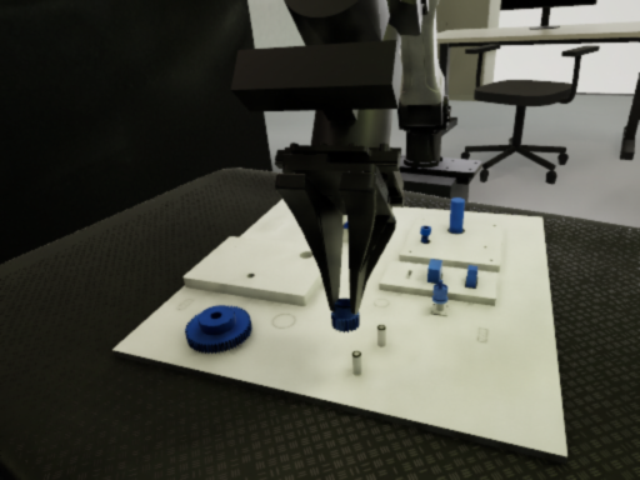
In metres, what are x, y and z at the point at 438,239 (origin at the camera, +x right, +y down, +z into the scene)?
(0.145, -0.001, 0.564)

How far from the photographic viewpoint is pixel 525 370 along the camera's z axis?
37.1 centimetres

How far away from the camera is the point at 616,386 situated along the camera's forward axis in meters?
0.359

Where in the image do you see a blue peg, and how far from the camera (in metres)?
(459,213), 0.562 metres

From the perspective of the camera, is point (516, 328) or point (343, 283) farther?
point (343, 283)

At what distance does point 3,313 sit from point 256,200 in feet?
1.264

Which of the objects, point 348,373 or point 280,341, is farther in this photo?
point 280,341

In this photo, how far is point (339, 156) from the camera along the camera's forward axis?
0.288m

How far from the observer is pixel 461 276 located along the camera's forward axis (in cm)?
48.5

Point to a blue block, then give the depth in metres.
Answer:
(435, 274), 0.473 metres

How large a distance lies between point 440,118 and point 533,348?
0.466 meters

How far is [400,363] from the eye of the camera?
1.278 feet

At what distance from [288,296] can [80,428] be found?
212 mm

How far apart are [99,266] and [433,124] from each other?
0.560 metres

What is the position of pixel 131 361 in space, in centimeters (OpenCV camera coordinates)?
(-17.6, 11.4, 42.9)

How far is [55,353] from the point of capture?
449mm

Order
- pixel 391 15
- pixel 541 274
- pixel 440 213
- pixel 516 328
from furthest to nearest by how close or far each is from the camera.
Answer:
1. pixel 440 213
2. pixel 541 274
3. pixel 516 328
4. pixel 391 15

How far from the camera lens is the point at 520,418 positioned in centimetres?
33.0

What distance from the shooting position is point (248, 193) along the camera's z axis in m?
0.805
